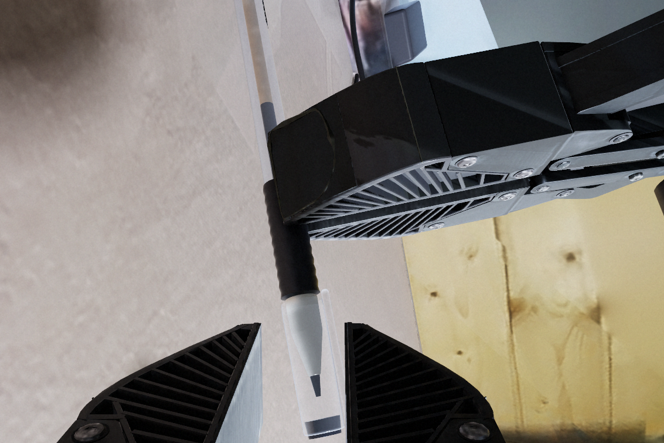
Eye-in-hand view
Give the two-axis move, ignoring depth, that centers the gripper on the spot at pixel (x=340, y=224).
Answer:
0.003 metres to the right and 0.031 metres up.
left/right distance from the fingertips to the spot at pixel (x=183, y=148)
Answer:
From here, 0.058 metres to the left.
For this image, determine the depth of the spot at pixel (x=183, y=148).
Answer:
0.214 metres, roughly.
